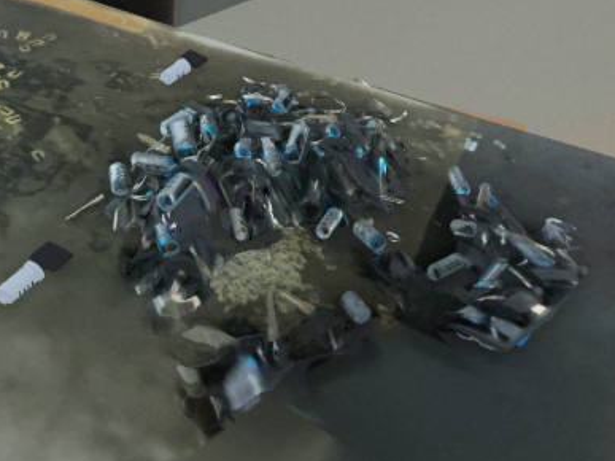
(1) what is distance of the point at column 253, row 99 to the camera
Solution: 64.1cm
(2) What's the z-distance of the point at column 296, row 234 from the camera?
Solution: 57.5cm
(3) Tell me the distance between the camera and the point at column 452, row 329.
Solution: 52.3cm
